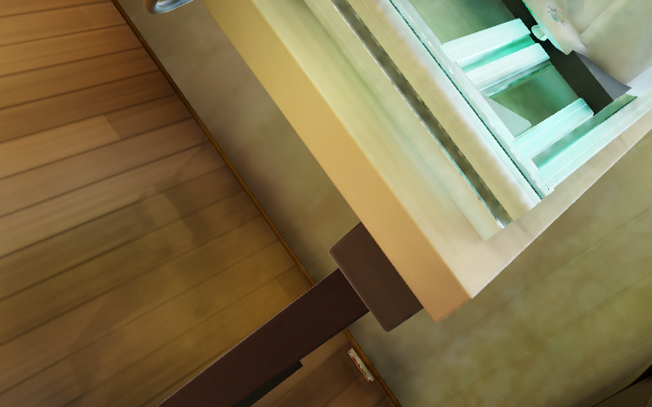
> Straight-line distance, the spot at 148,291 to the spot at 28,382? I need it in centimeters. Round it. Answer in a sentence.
As the crow flies, the spot at 148,291 to the spot at 28,382 is 27 cm.
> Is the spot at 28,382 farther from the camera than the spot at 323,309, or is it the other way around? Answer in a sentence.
Seen from the camera, of the spot at 28,382 and the spot at 323,309 the further one is the spot at 28,382.
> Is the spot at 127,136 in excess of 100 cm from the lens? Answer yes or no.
Yes
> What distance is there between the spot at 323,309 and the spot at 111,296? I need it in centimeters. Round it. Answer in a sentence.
The direct distance between the spot at 323,309 and the spot at 111,296 works out to 61 cm.
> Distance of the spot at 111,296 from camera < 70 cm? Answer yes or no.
No
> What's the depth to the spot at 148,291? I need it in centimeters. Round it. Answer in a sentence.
From the viewpoint of this photo, the spot at 148,291 is 147 cm away.
